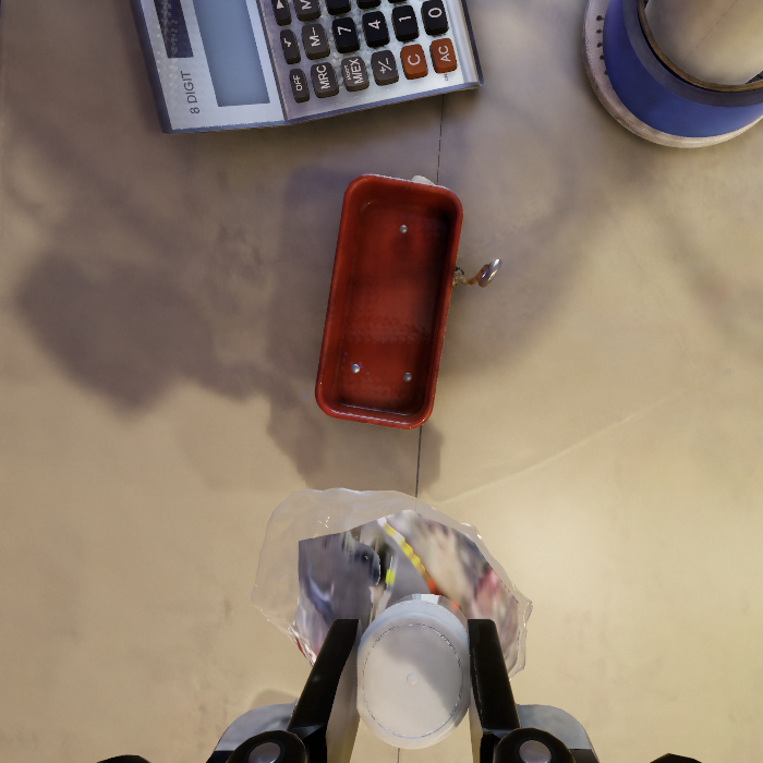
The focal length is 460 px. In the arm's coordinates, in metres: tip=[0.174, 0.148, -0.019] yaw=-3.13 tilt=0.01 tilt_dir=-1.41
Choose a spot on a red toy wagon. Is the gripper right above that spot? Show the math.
Red toy wagon: at (399, 324)
Where the gripper would land: (416, 641)
Gap right in the image ≈ -0.012 m
Gap up in the image ≈ 0.092 m
Image right, in the arm's axes = (cos(yaw), sin(yaw)) = (cos(-3.13), sin(-3.13)) = (-1.000, -0.012)
Image up, in the arm's axes = (-sin(yaw), cos(yaw)) = (0.012, -1.000)
Move = gap right × image right + gap up × image up = -0.012 × (-1.000, -0.012) + 0.092 × (0.012, -1.000) = (0.013, -0.092) m
New position = tip + move = (0.174, 0.148) + (0.013, -0.092) = (0.187, 0.056) m
Distance to move = √(0.013² + (-0.092)²) = 0.093 m
Lined up (within 0.02 m)? 0.093 ≥ 0.02, so no
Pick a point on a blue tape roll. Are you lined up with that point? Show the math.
Blue tape roll: at (646, 71)
Where the gripper would land: (416, 641)
Gap right in the image ≈ 0.093 m
Gap up in the image ≈ 0.198 m
Image right, in the arm's axes = (cos(yaw), sin(yaw)) = (cos(-3.13), sin(-3.13)) = (-1.000, -0.012)
Image up, in the arm's axes = (-sin(yaw), cos(yaw)) = (0.012, -1.000)
Move = gap right × image right + gap up × image up = 0.093 × (-1.000, -0.012) + 0.198 × (0.012, -1.000) = (-0.091, -0.199) m
New position = tip + move = (0.174, 0.148) + (-0.091, -0.199) = (0.083, -0.051) m
Distance to move = √((-0.091)² + (-0.199)²) = 0.219 m
Lined up (within 0.02 m)? 0.219 ≥ 0.02, so no
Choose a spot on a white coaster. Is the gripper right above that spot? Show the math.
White coaster: at (612, 100)
Where the gripper would land: (416, 641)
Gap right in the image ≈ 0.088 m
Gap up in the image ≈ 0.200 m
Image right, in the arm's axes = (cos(yaw), sin(yaw)) = (cos(-3.13), sin(-3.13)) = (-1.000, -0.012)
Image up, in the arm's axes = (-sin(yaw), cos(yaw)) = (0.012, -1.000)
Move = gap right × image right + gap up × image up = 0.088 × (-1.000, -0.012) + 0.200 × (0.012, -1.000) = (-0.086, -0.201) m
New position = tip + move = (0.174, 0.148) + (-0.086, -0.201) = (0.088, -0.053) m
Distance to move = √((-0.086)² + (-0.201)²) = 0.219 m
Lined up (within 0.02 m)? 0.219 ≥ 0.02, so no
